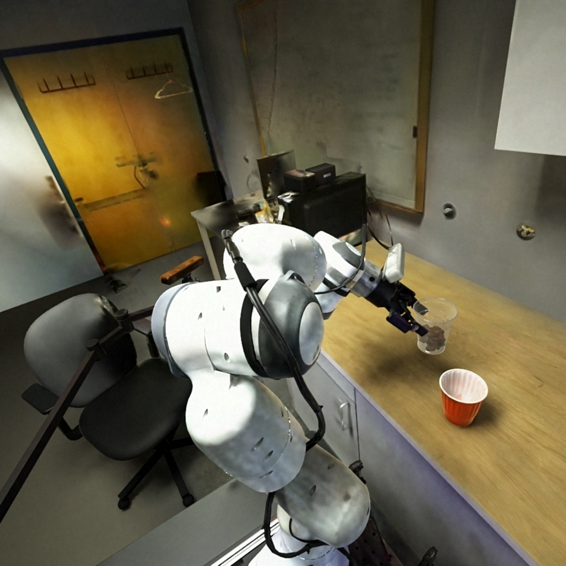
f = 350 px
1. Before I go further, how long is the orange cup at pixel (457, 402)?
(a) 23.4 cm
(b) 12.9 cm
(b) 12.9 cm
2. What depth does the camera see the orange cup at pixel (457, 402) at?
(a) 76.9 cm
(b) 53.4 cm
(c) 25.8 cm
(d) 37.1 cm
(a) 76.9 cm
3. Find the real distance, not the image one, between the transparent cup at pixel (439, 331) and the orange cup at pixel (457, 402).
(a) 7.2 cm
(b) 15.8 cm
(b) 15.8 cm
